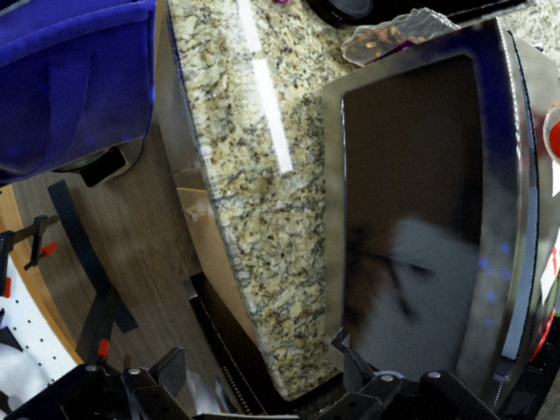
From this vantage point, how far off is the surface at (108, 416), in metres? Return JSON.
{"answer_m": 0.080}

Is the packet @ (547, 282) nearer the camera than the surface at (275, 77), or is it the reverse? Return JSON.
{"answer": "packet @ (547, 282)"}

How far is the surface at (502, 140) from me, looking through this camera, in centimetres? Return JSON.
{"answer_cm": 17.1}

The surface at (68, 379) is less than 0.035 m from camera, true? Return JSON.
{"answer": false}

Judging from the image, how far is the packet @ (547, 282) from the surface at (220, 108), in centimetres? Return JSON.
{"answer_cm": 47.5}

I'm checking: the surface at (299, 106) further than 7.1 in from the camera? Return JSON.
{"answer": true}

